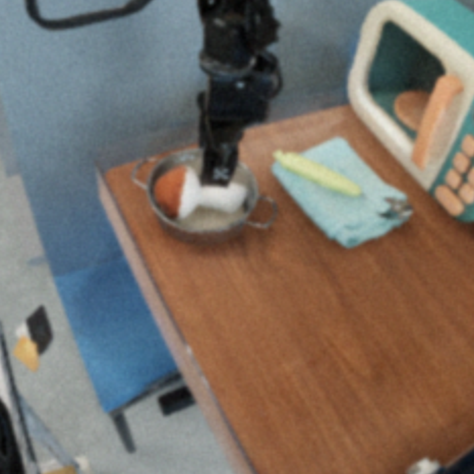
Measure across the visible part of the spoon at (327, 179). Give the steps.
Real span ≈ 9.5 cm
Edges: (274, 152), (359, 195)
Span in the image = √((359 − 274)² + (195 − 152)²) = 95 px
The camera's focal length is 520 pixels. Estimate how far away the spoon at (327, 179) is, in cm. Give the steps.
Distance from the camera = focal length × real span / span in the image = 520 × 9.5 / 95 = 52.0 cm
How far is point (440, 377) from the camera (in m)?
0.397
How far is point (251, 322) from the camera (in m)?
0.413
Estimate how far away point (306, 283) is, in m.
0.445
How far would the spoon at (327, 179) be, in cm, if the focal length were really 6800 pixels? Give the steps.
Distance from the camera = focal length × real span / span in the image = 6800 × 9.5 / 95 = 680.0 cm
